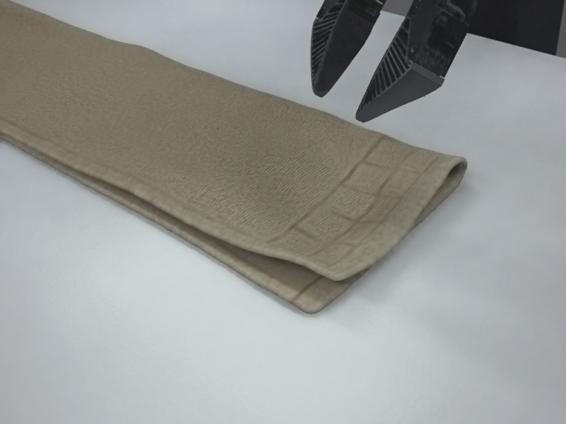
Is distance camera to point column 169, row 99 smaller than 80 centimetres? Write 1 for yes and 0 for no.
1
Give the 3D distance separating the long brown towel located at column 220, row 186 and point column 81, row 238. I need it in centimeters. Roughly is fine. Just the number.
10
What depth would a depth sensor at the camera report for the long brown towel located at column 220, row 186? I need it in centimeters. Roughly is fine. Just the number.
52
Point column 9, row 422 is less than 90 centimetres from camera, true? Write 1 for yes and 0 for no.
1
Depth comparison between point column 81, row 238 and point column 451, row 330: which is farther?
point column 81, row 238
